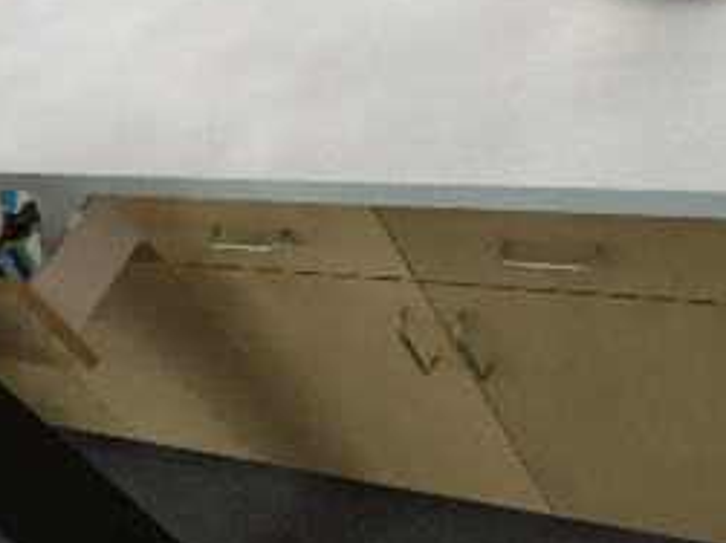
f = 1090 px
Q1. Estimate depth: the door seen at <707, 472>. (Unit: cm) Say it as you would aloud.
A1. One hundred thirty-one centimetres

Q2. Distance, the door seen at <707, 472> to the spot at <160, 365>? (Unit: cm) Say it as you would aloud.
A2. Eighty-four centimetres

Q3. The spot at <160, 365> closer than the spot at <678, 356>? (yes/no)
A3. No

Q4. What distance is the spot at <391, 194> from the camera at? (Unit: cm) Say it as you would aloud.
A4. One hundred six centimetres

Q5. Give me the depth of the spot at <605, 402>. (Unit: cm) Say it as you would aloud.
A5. One hundred twenty-seven centimetres

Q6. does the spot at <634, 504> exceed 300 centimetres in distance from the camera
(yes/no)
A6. No

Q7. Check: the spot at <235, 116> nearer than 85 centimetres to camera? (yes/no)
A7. No

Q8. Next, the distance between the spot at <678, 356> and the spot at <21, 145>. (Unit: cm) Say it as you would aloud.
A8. Eighty-two centimetres

